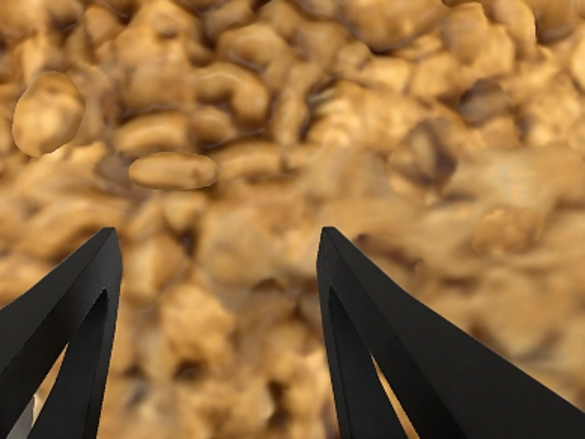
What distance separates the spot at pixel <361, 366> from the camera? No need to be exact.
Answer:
10 centimeters
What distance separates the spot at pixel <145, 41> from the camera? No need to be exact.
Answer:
17 centimeters
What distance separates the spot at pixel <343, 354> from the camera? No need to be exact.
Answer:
10 centimeters
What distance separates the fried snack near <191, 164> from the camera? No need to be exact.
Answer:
17 centimeters
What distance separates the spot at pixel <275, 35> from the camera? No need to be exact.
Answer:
18 centimeters
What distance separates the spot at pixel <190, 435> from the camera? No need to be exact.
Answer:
16 centimeters
